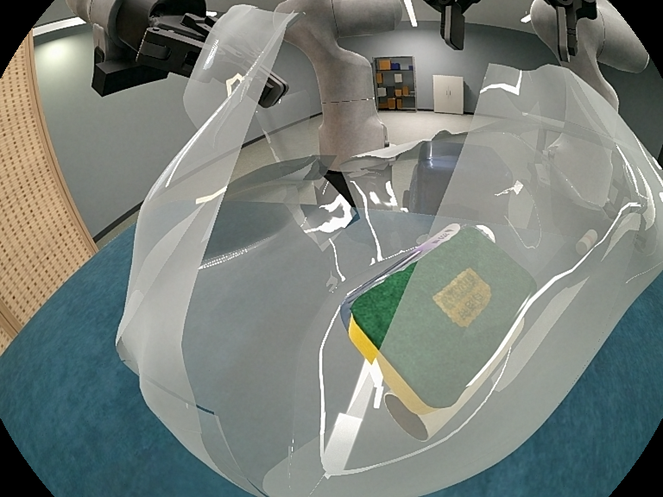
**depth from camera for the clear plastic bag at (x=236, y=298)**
about 0.168 m

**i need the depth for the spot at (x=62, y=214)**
about 0.582 m

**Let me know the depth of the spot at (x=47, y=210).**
about 0.509 m

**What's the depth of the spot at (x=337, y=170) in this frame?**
about 0.502 m

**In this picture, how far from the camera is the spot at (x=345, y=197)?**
about 0.533 m

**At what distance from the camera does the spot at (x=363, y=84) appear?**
about 0.409 m

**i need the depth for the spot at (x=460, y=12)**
about 0.132 m

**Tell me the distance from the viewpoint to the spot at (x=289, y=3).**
about 0.318 m

